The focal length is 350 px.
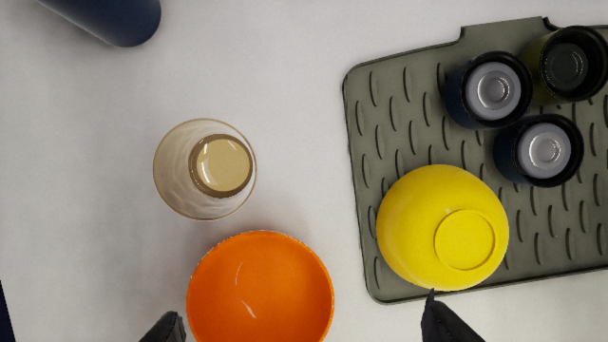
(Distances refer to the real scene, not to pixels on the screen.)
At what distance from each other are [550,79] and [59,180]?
0.448m

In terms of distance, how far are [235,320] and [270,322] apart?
0.106 ft

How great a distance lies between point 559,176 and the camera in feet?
1.013

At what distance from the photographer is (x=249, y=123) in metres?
0.320

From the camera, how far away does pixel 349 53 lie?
32.1cm

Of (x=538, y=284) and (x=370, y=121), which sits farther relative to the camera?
(x=538, y=284)

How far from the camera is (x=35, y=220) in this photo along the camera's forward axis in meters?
0.315

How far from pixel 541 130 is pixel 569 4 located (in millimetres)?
135

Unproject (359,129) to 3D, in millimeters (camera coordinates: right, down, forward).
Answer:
(52, -38, 322)

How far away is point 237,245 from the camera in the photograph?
308 millimetres

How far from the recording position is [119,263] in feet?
1.056

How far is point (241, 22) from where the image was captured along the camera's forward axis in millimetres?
314

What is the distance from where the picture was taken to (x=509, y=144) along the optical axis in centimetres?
30.2

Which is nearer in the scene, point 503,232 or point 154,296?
point 503,232

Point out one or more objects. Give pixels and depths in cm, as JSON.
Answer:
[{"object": "amber drinking glass", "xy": [208, 188], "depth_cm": 31.3}, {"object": "navy lid", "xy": [541, 148], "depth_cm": 30.2}, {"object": "yellow bowl", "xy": [438, 237], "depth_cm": 27.4}]

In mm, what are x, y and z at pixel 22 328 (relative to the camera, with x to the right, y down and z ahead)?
(-261, 146, 321)

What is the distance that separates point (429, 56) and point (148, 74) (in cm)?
25.9

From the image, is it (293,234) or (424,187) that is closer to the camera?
(424,187)
